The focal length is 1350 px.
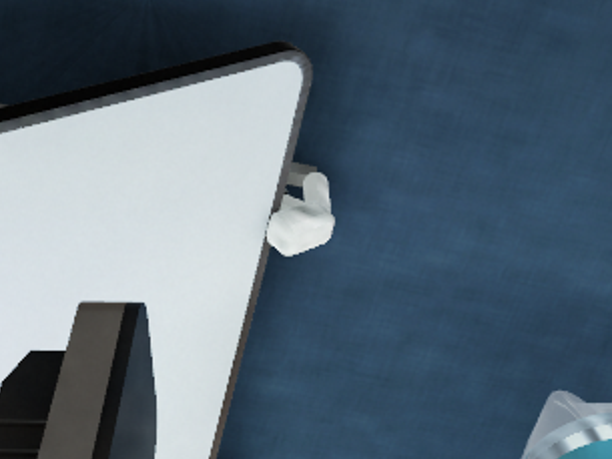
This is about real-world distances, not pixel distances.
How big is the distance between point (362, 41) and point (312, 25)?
0.053ft

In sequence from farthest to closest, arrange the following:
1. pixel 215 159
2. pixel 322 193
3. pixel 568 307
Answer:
pixel 568 307 > pixel 322 193 > pixel 215 159

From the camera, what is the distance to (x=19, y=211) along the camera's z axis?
1.089ft

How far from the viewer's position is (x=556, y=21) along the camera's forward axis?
40.5 centimetres

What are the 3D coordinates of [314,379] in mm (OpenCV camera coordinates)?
(3, 55, 494)

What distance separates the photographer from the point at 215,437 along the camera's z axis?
0.465 meters

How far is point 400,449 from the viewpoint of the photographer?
51.5 cm

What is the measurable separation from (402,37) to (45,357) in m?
0.282

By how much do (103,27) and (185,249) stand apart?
75 millimetres

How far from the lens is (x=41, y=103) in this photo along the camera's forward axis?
0.319m

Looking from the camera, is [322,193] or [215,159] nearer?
[215,159]

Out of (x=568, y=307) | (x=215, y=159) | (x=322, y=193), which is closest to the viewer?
(x=215, y=159)

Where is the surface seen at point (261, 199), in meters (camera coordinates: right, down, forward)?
(-0.013, -0.009, 0.401)

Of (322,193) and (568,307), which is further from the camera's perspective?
(568,307)

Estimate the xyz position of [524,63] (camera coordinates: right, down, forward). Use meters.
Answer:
(0.067, -0.051, 0.414)

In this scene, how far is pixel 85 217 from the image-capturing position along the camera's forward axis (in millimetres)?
350

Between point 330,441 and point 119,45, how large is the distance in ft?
0.597

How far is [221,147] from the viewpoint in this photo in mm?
372

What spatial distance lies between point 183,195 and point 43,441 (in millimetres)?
248

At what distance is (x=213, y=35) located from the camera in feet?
1.346

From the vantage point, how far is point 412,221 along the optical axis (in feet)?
1.478

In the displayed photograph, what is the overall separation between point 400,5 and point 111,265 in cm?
11.7
